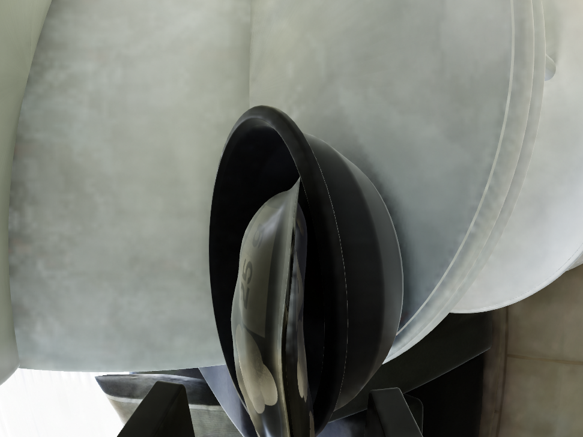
What's the remaining forward stroke to point 4,92? Answer in centimeters.
~12.4 cm.
Is point 21,156 inside 40 cm of the manipulator's finger tips? True or false?
True.
Would point 493,133 remain out ahead of the end effector after it moves 4.8 cm forward? True or false?
False.
